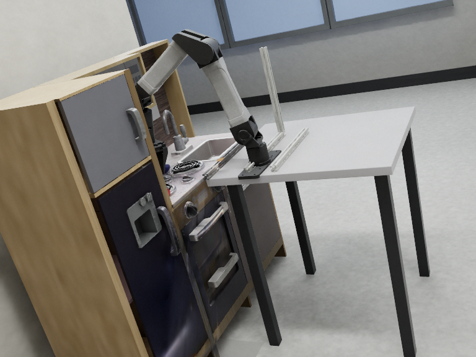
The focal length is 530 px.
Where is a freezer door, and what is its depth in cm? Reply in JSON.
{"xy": [93, 119], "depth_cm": 136.3}
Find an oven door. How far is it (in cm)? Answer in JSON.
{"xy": [214, 234], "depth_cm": 187.6}
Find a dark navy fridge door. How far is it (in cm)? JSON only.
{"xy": [162, 282], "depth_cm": 158.0}
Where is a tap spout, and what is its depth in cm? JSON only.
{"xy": [165, 114], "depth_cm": 202.5}
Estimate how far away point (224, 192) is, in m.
1.928
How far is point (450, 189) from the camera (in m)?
2.600
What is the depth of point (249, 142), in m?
1.572
